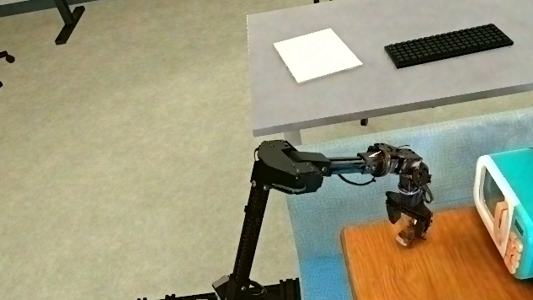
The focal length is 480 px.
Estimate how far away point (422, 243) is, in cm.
99.6
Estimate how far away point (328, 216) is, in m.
1.17
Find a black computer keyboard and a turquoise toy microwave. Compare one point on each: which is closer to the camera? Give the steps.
Black computer keyboard: at (399, 53), depth ≈ 147.5 cm
Turquoise toy microwave: at (506, 198), depth ≈ 86.9 cm
Compare the depths: 86.9 < 147.5
Closer to the camera: turquoise toy microwave
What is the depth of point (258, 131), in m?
1.33
